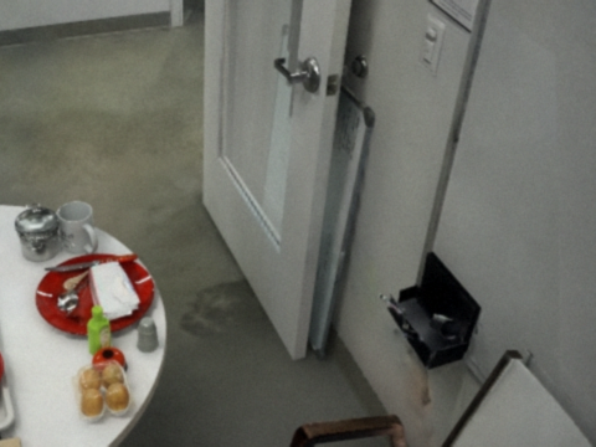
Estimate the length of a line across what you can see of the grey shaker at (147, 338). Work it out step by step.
Real span ≈ 7.7 cm
Endpoints: (147, 316), (147, 352)
Apparent span = 352 − 316 = 36 px
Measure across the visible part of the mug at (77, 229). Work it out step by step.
Real span ≈ 12.6 cm
Endpoints: (74, 201), (80, 254)
Apparent span = √((80 − 74)² + (254 − 201)²) = 53 px
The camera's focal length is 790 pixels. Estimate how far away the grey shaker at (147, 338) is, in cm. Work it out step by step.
Distance from the camera = focal length × real span / apparent span = 790 × 7.7 / 36 = 169.0 cm
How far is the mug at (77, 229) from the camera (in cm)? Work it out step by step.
Distance from the camera = focal length × real span / apparent span = 790 × 12.6 / 53 = 187.8 cm
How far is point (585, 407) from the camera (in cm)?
145.3
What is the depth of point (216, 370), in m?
2.547
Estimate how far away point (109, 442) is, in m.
1.437
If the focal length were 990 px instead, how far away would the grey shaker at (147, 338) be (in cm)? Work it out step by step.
Distance from the camera = focal length × real span / apparent span = 990 × 7.7 / 36 = 211.8 cm
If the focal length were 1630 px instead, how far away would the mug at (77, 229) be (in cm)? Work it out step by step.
Distance from the camera = focal length × real span / apparent span = 1630 × 12.6 / 53 = 387.5 cm
